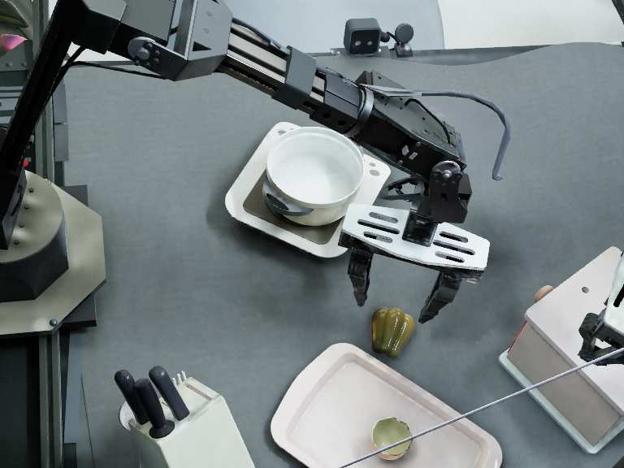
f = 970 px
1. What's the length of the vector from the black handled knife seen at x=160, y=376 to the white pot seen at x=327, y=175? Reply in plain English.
A string stretched from the black handled knife seen at x=160, y=376 to the white pot seen at x=327, y=175 would measure 40.8 cm.
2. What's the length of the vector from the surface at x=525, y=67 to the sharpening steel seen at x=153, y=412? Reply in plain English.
A string stretched from the surface at x=525, y=67 to the sharpening steel seen at x=153, y=412 would measure 79.5 cm.
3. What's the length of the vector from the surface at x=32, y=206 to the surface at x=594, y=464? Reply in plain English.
A string stretched from the surface at x=32, y=206 to the surface at x=594, y=464 would measure 66.0 cm.
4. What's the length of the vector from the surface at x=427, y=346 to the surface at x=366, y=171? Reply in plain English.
A string stretched from the surface at x=427, y=346 to the surface at x=366, y=171 would measure 23.4 cm.
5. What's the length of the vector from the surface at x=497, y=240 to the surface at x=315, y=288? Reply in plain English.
A string stretched from the surface at x=497, y=240 to the surface at x=315, y=288 would measure 24.3 cm.
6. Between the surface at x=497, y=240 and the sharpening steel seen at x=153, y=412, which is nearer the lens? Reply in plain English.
In the comparison between the sharpening steel seen at x=153, y=412 and the surface at x=497, y=240, the closer to the camera is the sharpening steel seen at x=153, y=412.
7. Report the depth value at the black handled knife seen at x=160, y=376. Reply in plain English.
The range from the camera to the black handled knife seen at x=160, y=376 is 85.1 cm.
